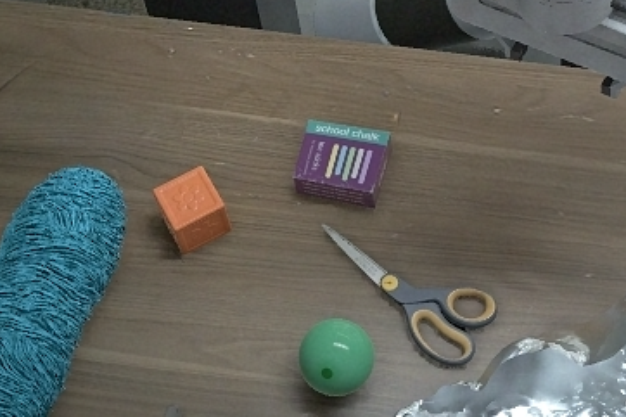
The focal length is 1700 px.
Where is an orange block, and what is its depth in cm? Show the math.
Position in the image: (194, 205)
Opposite edges: (176, 178), (209, 241)
Size in pixels = sqrt((209 - 176)**2 + (241 - 178)**2) = 71 px
True size ~ 7.3 cm
Depth = focal length * true size / size in pixels = 1700 * 7.3 / 71 = 174.8 cm
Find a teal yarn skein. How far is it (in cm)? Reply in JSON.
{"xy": [26, 331], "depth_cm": 155.8}
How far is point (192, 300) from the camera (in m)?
1.662
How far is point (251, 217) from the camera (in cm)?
170.8
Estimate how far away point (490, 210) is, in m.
1.696
